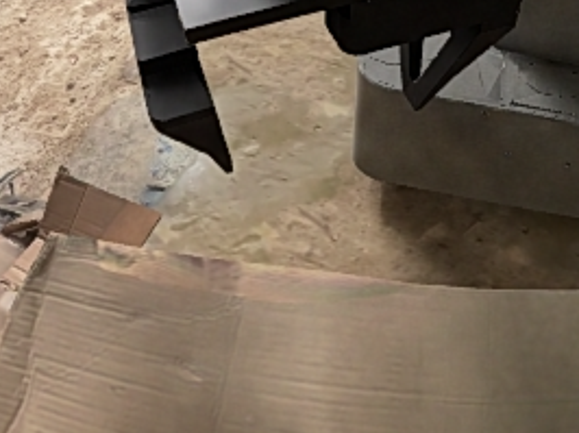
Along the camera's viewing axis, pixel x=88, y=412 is 25.6 cm out.
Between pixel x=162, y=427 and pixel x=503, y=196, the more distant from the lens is pixel x=503, y=196.
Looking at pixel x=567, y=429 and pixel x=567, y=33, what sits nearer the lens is pixel x=567, y=429.
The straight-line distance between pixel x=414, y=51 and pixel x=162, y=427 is 21.2 cm.
